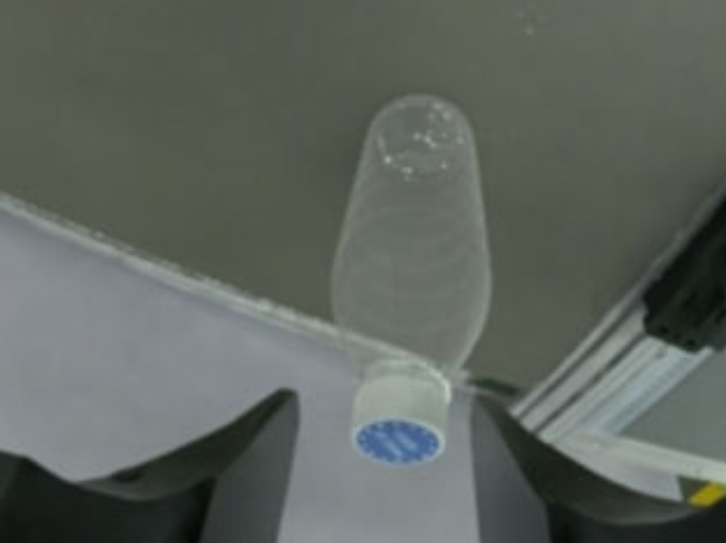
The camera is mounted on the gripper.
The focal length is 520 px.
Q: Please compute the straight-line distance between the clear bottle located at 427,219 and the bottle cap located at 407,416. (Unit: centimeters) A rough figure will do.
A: Straight line: 8cm.
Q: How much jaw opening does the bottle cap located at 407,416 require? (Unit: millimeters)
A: About 28mm across.
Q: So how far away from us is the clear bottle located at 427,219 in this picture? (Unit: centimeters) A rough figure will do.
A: I'd say 19cm.
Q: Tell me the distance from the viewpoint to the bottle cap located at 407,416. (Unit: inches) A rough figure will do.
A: Maybe 6in.
